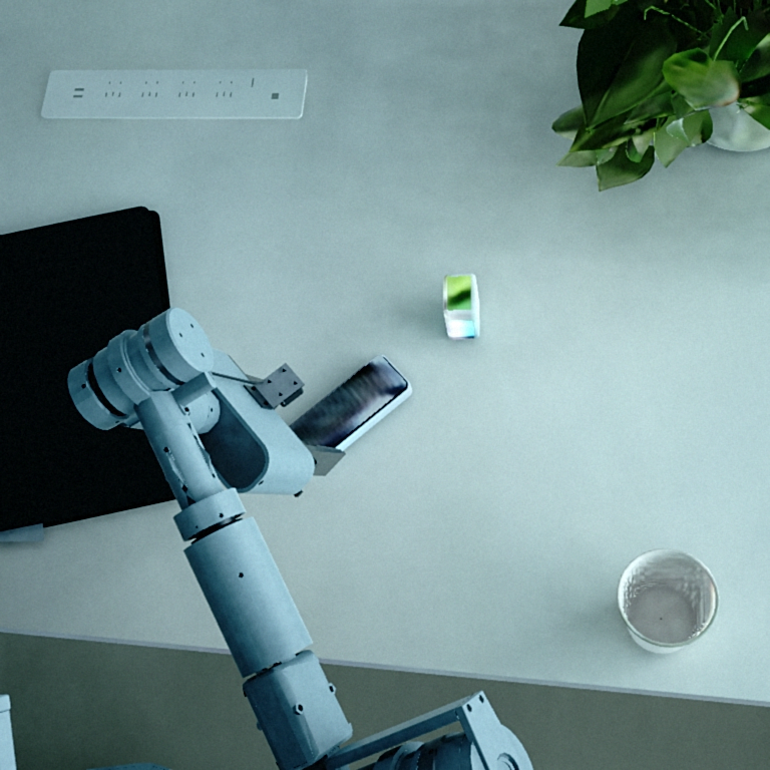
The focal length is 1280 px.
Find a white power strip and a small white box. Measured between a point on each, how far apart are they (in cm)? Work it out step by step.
White power strip: pixel (64, 102), depth ~ 142.0 cm
Small white box: pixel (454, 303), depth ~ 119.8 cm
Gap across the image ~ 48.4 cm
Depth gap = 142.0 - 119.8 = 22.2 cm
Distance = sqrt(gap across the image**2 + depth gap**2) = sqrt(48.4**2 + 22.2**2) = 53.2 cm
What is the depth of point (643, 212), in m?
1.277
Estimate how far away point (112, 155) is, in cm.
138.7
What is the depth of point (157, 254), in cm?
132.9
